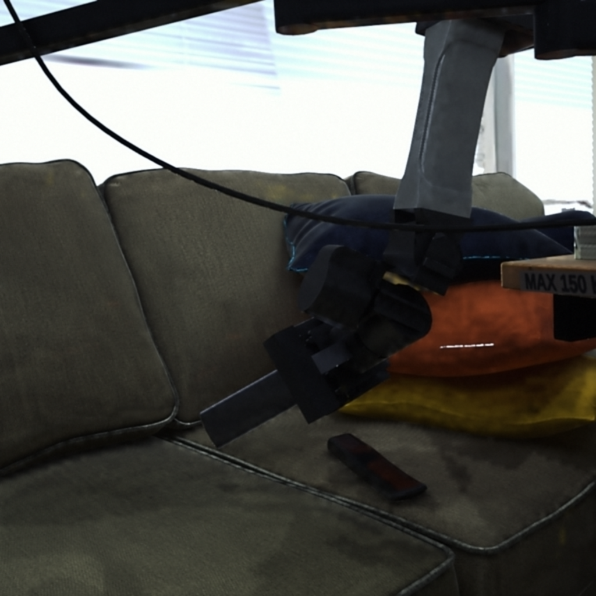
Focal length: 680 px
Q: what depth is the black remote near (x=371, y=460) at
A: The depth is 89.3 cm.
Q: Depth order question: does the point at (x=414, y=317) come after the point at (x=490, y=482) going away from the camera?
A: no
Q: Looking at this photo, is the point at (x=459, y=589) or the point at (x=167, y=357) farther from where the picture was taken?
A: The point at (x=167, y=357) is further away.
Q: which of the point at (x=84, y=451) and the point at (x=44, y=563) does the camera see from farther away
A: The point at (x=84, y=451) is farther.
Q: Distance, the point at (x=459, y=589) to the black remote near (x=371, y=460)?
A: It comes to 21.3 cm.
